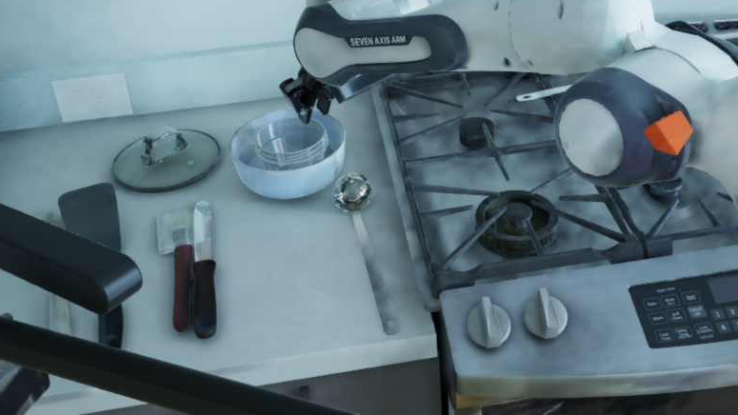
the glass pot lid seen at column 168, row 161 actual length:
0.17 m
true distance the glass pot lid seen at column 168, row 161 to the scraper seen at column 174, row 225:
0.15 m
